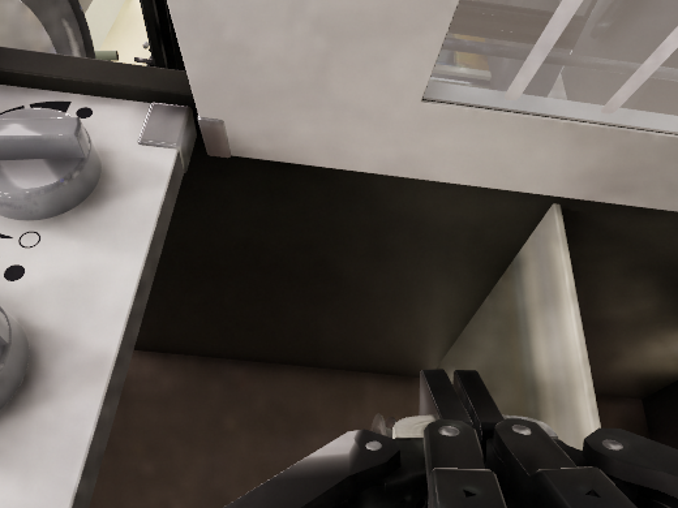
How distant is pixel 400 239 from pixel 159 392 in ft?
0.828

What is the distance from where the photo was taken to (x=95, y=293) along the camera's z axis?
0.560 ft

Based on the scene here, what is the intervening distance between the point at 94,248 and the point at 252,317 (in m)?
0.200

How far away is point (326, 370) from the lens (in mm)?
446

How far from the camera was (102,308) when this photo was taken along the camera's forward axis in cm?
16.8

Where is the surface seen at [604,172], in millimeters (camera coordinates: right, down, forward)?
(101, -30, 204)

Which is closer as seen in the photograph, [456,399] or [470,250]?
[456,399]

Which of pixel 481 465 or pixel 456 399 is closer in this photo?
pixel 481 465

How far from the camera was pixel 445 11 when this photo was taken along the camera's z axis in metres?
0.140

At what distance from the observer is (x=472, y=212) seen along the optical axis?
25.8cm

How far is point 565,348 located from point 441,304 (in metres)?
0.121

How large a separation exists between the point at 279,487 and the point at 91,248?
4.53 inches

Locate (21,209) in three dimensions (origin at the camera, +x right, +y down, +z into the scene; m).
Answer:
(-0.101, -0.014, 0.177)

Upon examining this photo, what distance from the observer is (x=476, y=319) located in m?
0.340

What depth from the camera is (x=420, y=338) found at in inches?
15.04

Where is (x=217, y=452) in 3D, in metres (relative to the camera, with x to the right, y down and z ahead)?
(-0.090, 0.149, 0.405)

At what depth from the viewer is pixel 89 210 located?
0.187 meters

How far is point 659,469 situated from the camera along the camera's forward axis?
103mm

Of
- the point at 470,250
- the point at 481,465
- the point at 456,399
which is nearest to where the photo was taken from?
the point at 481,465

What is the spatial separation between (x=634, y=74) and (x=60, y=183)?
17.7 centimetres

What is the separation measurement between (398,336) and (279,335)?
0.283ft

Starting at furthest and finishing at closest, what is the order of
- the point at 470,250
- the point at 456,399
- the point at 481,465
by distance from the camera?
the point at 470,250 > the point at 456,399 > the point at 481,465
